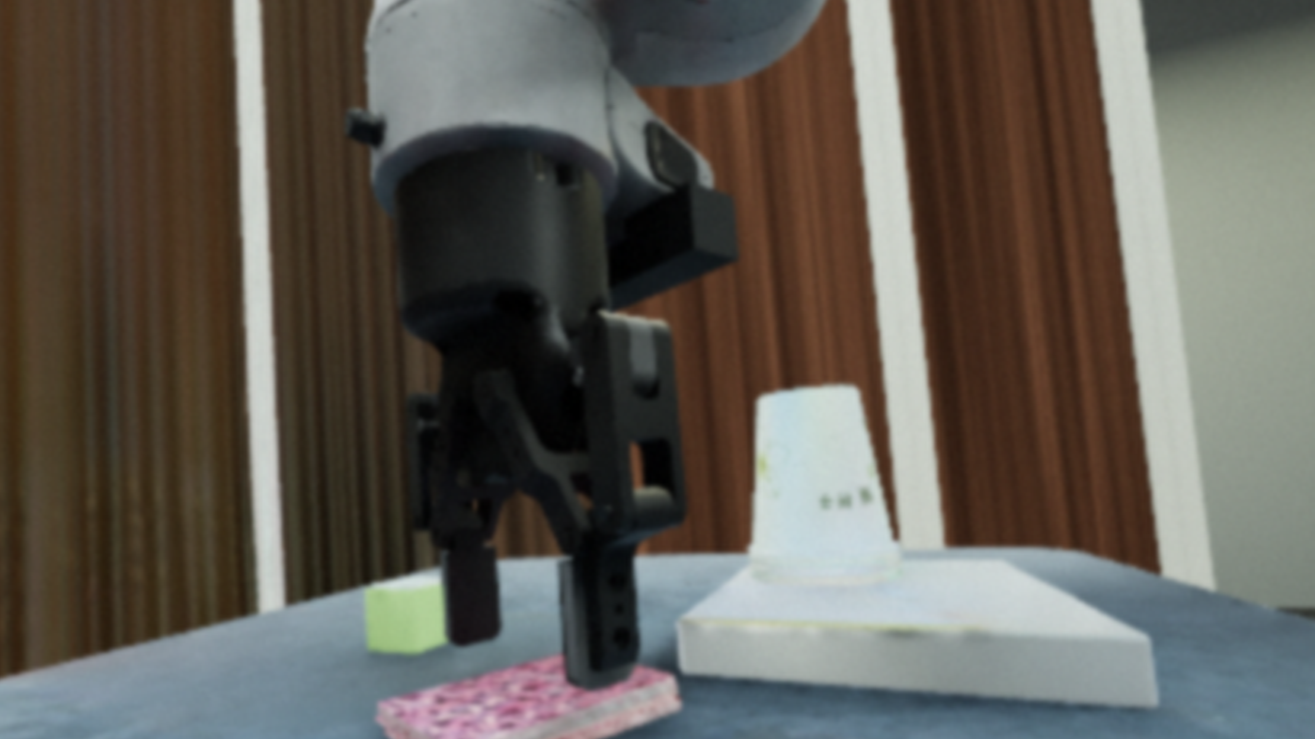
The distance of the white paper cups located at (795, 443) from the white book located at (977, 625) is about 130 millimetres.
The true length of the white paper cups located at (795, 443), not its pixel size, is 90 millimetres.
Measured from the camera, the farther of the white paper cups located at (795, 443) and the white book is the white paper cups.
